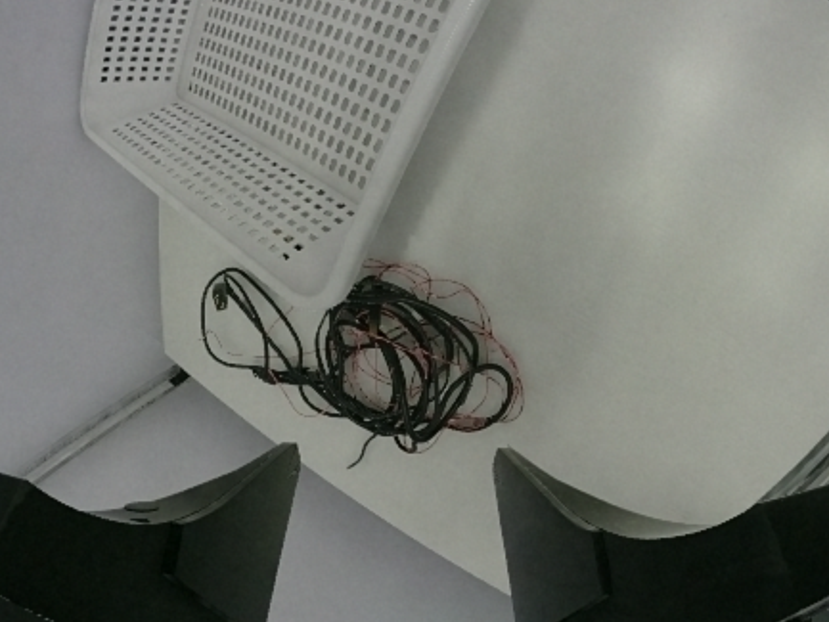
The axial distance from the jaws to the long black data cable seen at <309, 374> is 0.220 m.
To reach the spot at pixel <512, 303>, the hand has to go right.
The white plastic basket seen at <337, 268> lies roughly 0.127 m from the fingertips.
